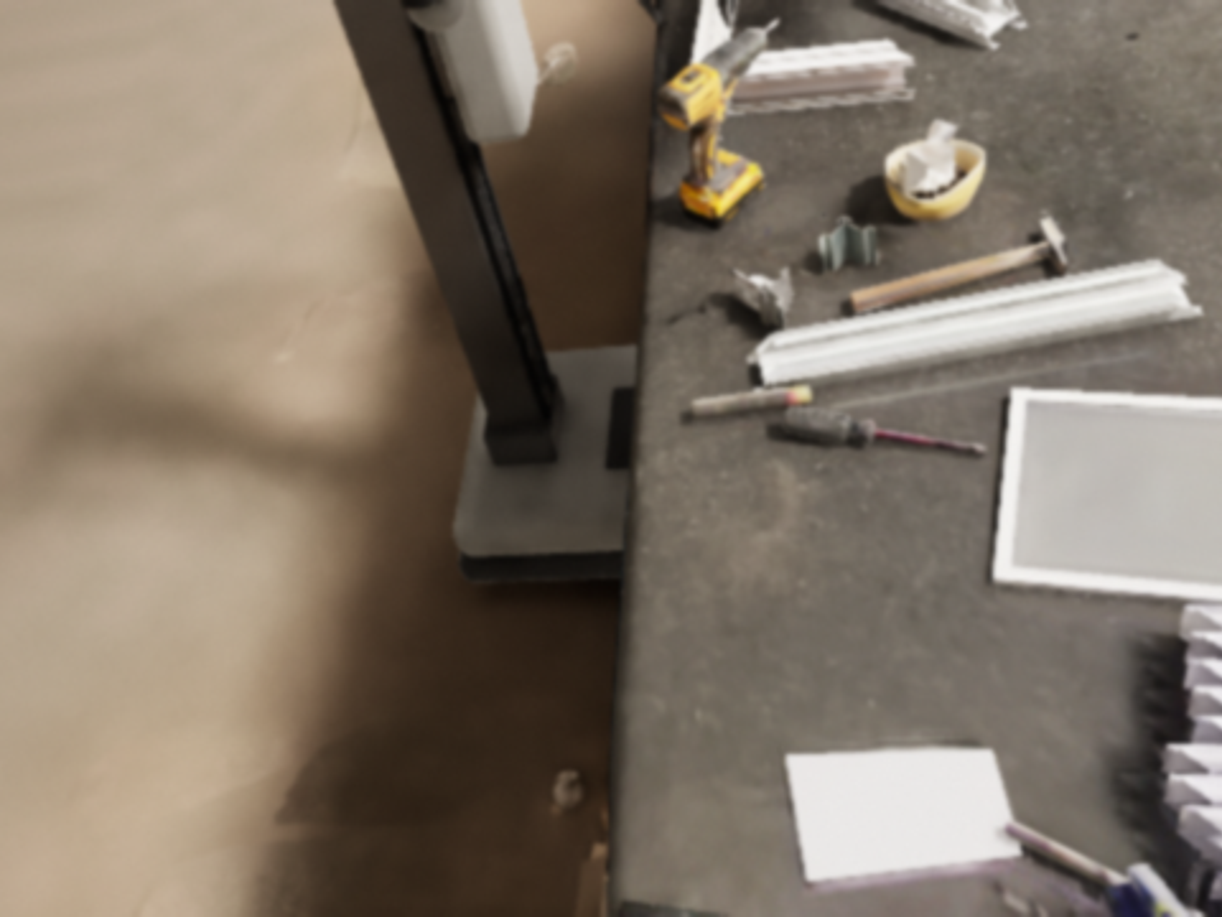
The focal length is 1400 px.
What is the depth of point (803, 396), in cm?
161.5
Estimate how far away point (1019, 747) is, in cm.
130.8
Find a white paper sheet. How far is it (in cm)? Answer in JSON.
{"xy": [958, 824], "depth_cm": 127.2}
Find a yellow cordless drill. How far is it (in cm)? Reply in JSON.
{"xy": [706, 182], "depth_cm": 182.1}
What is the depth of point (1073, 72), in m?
1.878
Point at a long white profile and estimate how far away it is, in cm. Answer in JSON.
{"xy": [1090, 299], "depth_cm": 159.6}
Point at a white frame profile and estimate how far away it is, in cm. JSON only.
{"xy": [762, 90], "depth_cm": 198.4}
